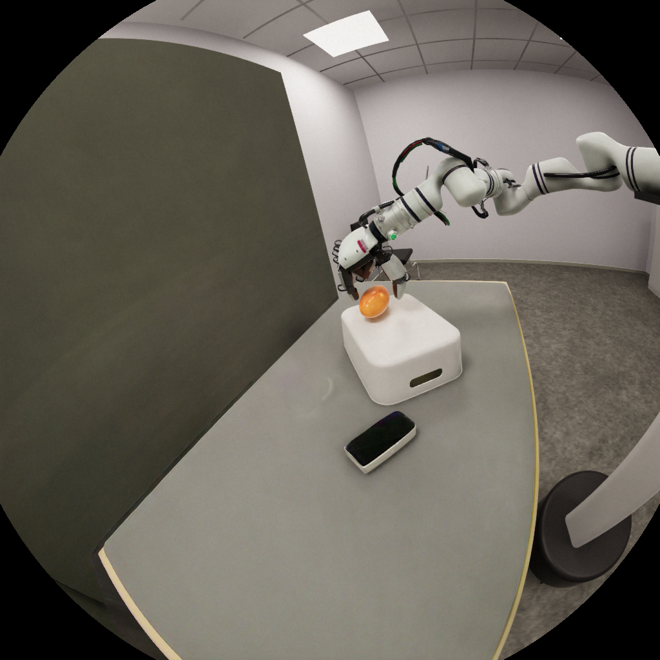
Operator: Find how much deeper the spot at (238, 125) is than the white box seen at (406, 351) in this image. Answer in cm. No need to be exact.
Robot: 19 centimeters
Operator: What's the spatial distance between the orange mango seen at (377, 296) and the white box seen at (406, 351), in cm? No need to be exact.
Robot: 15 centimeters
Operator: Estimate the distance from the camera to the orange mango seen at (377, 296). Answer in cm. No need to be exact.
Robot: 53 centimeters
Operator: Tell me the distance from the viewpoint to the spot at (559, 504). Answer in cm. No need to be exact.
Robot: 47 centimeters
Operator: In this image, is the spot at (509, 348) over 40 centimeters away from the camera? Reply YES or NO.
Robot: YES
Operator: What is the distance between the camera and the spot at (562, 501), in cm? No need to be exact.
Robot: 47 centimeters
Operator: What's the straight distance from the spot at (345, 394) over to the spot at (184, 360), in cm? No need to be exact.
Robot: 40 centimeters
Operator: Depth reading at the spot at (345, 394), in cm? No need to be exact.
Robot: 50 centimeters
